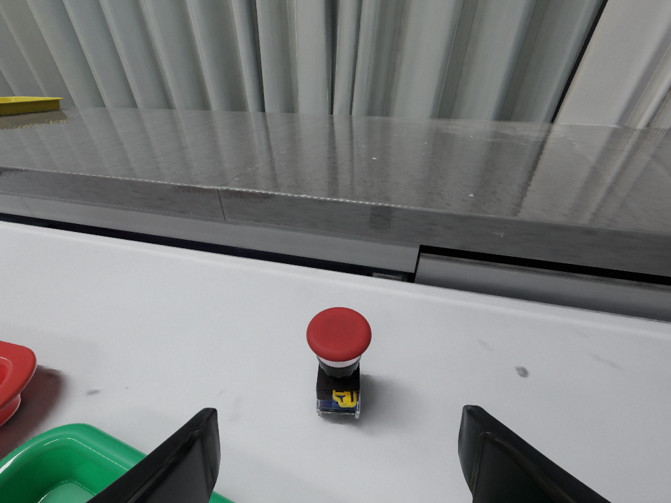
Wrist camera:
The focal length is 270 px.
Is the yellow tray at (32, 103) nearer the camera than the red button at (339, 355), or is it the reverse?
The red button.
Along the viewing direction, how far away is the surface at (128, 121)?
26.2 inches.
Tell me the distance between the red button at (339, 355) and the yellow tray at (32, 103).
49.2 inches.
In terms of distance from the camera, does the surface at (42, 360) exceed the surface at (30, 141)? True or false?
False.
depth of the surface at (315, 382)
8.1 inches.
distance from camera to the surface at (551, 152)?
16.2 inches.
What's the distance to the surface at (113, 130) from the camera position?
22.2 inches.
